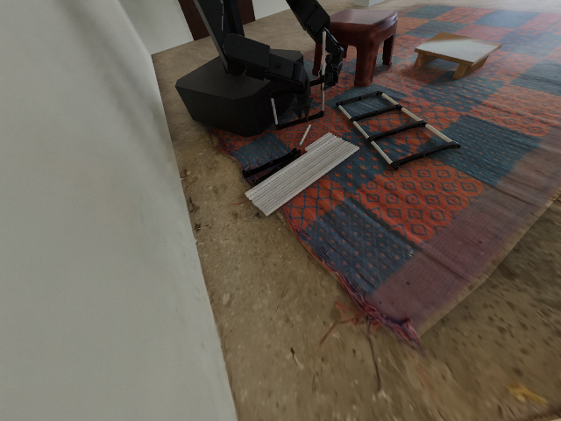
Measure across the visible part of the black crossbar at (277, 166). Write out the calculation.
True span ≈ 29.9 cm
Opposite edges: (252, 184), (301, 151)
Apparent span = √((301 - 252)² + (184 - 151)²) = 59 px
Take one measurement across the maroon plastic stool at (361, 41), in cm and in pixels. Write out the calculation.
True span ≈ 47.2 cm
Opposite edges: (360, 86), (363, 9)
Apparent span = √((363 - 360)² + (86 - 9)²) = 77 px
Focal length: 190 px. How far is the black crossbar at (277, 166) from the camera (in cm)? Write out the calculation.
Distance = focal length × true span / apparent span = 190 × 29.9 / 59 = 96.3 cm
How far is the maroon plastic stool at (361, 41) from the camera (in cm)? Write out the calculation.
Distance = focal length × true span / apparent span = 190 × 47.2 / 77 = 116.5 cm
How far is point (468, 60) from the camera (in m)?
1.104
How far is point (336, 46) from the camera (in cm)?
100.8
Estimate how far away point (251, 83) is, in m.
1.007
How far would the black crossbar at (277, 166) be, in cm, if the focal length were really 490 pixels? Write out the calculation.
Distance = focal length × true span / apparent span = 490 × 29.9 / 59 = 248.3 cm
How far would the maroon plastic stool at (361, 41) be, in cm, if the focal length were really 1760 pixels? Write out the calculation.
Distance = focal length × true span / apparent span = 1760 × 47.2 / 77 = 1078.9 cm
